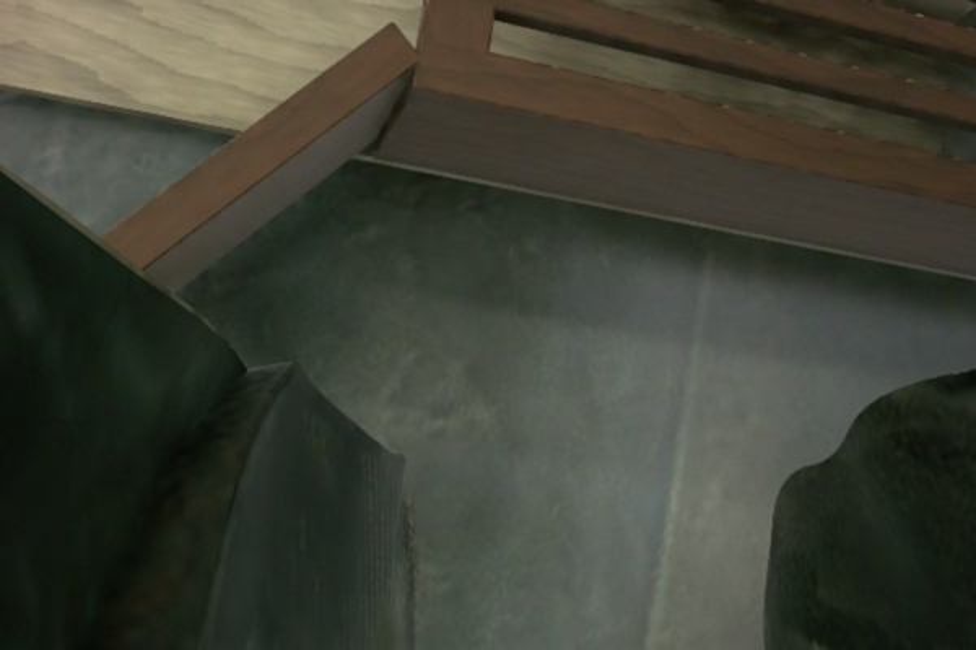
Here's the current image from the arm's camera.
what's the forward distance to the spot at <140, 129> from the fingertips along the gripper's axis
I need it in cm. Leave out the unit. 9.0
Is the spot at <537, 580> still farther away than 3cm along the line the tool tip is pointing? yes
I need to line up with the spot at <537, 580>. How far sideways (cm)? Leave out the unit. Count left as positive. 0.3
how much to nudge the hand left or right for the spot at <140, 129>
I need it in cm. Leave out the unit. Count left as positive. 6.2
